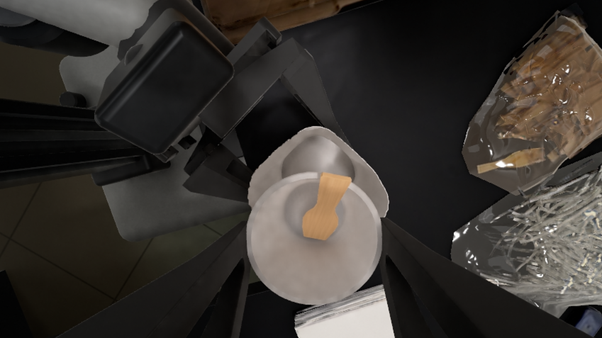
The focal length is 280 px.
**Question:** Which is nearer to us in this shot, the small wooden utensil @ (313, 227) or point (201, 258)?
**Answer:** Point (201, 258).

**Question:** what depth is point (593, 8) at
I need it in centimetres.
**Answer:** 23.0 cm.

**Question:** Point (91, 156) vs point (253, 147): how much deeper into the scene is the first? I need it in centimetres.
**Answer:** 19.6 cm.

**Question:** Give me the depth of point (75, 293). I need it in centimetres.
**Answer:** 95.8 cm.

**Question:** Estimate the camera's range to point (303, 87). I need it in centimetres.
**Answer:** 16.7 cm.

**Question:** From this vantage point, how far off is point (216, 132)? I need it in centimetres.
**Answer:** 16.7 cm.

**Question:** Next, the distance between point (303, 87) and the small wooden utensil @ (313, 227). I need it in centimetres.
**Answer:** 8.2 cm.

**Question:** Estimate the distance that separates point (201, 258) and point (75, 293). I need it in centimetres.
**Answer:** 118.2 cm.

